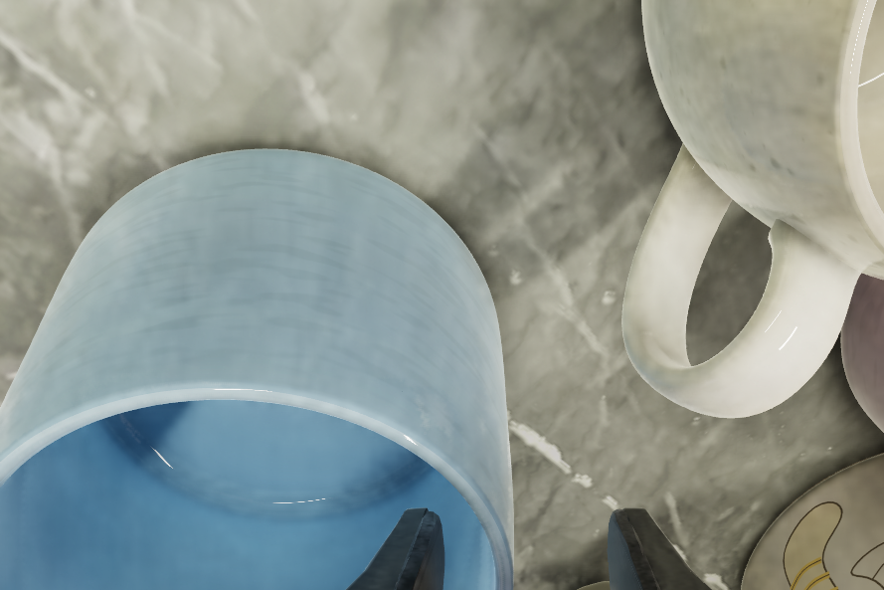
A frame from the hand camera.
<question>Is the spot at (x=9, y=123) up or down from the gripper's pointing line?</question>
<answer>It's up in the gripper's frame.</answer>
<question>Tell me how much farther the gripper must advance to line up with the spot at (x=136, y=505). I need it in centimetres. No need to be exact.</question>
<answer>The spot at (x=136, y=505): 5 cm.</answer>
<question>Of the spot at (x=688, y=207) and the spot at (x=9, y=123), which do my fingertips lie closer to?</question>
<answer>That's the spot at (x=688, y=207).</answer>
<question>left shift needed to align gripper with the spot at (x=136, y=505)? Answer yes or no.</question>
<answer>Yes.</answer>
